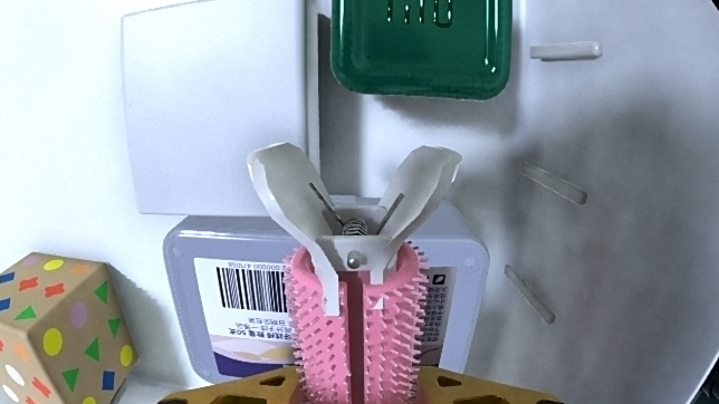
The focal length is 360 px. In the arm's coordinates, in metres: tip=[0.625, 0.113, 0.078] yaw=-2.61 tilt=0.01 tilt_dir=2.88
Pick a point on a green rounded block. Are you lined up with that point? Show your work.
Green rounded block: at (438, 38)
Where the gripper would land: (358, 350)
Error right in the picture ≈ 0.019 m
Error up in the picture ≈ 0.083 m
Picture right, in the arm's axes = (cos(yaw), sin(yaw)) = (cos(-2.61), sin(-2.61)) = (-0.862, -0.507)
Picture up, in the arm's axes = (-sin(yaw), cos(yaw)) = (0.507, -0.862)
Move = error right · picture right + error up · picture up = 0.019 · (-0.862, -0.507) + 0.083 · (0.507, -0.862) = (0.026, -0.081) m
Goal = tip + move = (0.625, 0.113) + (0.026, -0.081) = (0.651, 0.032) m
Length of the move = √(0.026² + (-0.081)²) = 0.085 m
Lined up (within 0.02 m)? 0.085 ≥ 0.02, so no
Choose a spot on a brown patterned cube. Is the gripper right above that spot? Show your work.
Brown patterned cube: at (66, 326)
Where the gripper would land: (358, 350)
Error right in the picture ≈ -0.108 m
Error up in the picture ≈ -0.002 m
Picture right, in the arm's axes = (cos(yaw), sin(yaw)) = (cos(-2.61), sin(-2.61)) = (-0.862, -0.507)
Picture up, in the arm's axes = (-sin(yaw), cos(yaw)) = (0.507, -0.862)
Move = error right · picture right + error up · picture up = -0.108 · (-0.862, -0.507) + (-0.002) · (0.507, -0.862) = (0.092, 0.056) m
Goal = tip + move = (0.625, 0.113) + (0.092, 0.056) = (0.717, 0.169) m
Length of the move = √(0.092² + 0.056²) = 0.108 m
Lined up (within 0.02 m)? 0.108 ≥ 0.02, so no
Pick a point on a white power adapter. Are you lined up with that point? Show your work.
White power adapter: at (190, 101)
Where the gripper would land: (358, 350)
Error right in the picture ≈ -0.040 m
Error up in the picture ≈ 0.071 m
Picture right, in the arm's axes = (cos(yaw), sin(yaw)) = (cos(-2.61), sin(-2.61)) = (-0.862, -0.507)
Picture up, in the arm's axes = (-sin(yaw), cos(yaw)) = (0.507, -0.862)
Move = error right · picture right + error up · picture up = -0.040 · (-0.862, -0.507) + 0.071 · (0.507, -0.862) = (0.070, -0.041) m
Goal = tip + move = (0.625, 0.113) + (0.070, -0.041) = (0.695, 0.072) m
Length of the move = √(0.070² + (-0.041)²) = 0.081 m
Lined up (within 0.02 m)? 0.081 ≥ 0.02, so no
